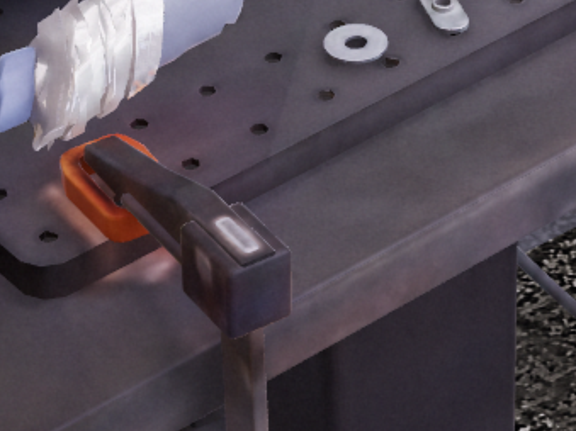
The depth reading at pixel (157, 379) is 88.1 centimetres.
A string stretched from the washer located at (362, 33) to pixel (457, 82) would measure 3.3 centimetres.
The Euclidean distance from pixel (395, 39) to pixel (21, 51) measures 41.6 centimetres.
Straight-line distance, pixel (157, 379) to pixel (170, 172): 5.8 centimetres.
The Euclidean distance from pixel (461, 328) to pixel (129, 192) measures 19.9 centimetres.
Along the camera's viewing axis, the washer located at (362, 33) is 97.6 centimetres out.
